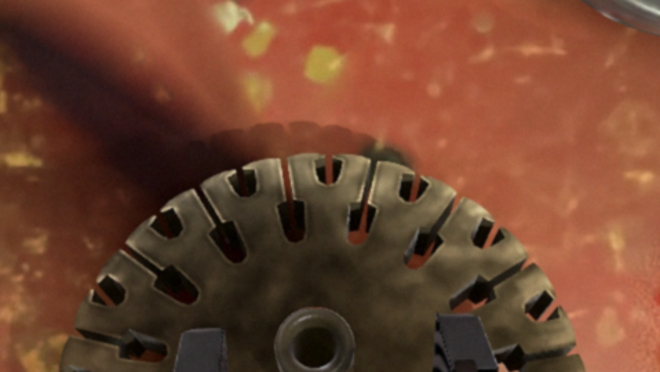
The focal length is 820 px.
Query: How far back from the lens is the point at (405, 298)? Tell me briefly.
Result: The depth of the point at (405, 298) is 8.3 inches.
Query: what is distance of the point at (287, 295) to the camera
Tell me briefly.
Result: The point at (287, 295) is at a depth of 8.3 inches.
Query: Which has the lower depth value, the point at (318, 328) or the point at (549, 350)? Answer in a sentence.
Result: For the point at (318, 328) versus the point at (549, 350), closer to the camera is the point at (318, 328).
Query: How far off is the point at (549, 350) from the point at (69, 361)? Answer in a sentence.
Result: A string stretched from the point at (69, 361) to the point at (549, 350) would measure 4.7 inches.
